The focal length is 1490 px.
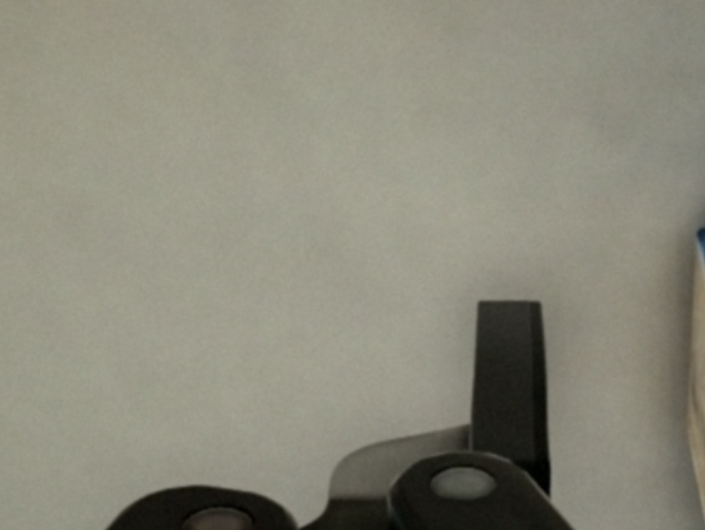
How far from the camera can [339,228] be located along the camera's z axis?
0.19 m

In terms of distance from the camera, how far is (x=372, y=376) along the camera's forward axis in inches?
7.56

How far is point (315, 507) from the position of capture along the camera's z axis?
199 mm

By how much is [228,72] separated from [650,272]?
2.25 inches

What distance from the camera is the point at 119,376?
0.20 m

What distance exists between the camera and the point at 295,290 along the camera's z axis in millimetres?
189

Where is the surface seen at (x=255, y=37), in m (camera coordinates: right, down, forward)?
(-0.012, -0.027, 0.179)

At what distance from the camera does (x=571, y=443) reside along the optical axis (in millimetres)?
192

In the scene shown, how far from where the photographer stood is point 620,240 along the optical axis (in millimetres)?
182

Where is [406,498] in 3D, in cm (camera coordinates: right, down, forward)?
(0.4, 1.8, 11.5)

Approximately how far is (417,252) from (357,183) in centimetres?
1.1

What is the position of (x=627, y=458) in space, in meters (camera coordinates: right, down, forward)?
(0.036, 0.025, 0.192)

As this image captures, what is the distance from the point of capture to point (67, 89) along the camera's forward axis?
184mm

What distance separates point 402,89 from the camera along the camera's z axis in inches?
7.04
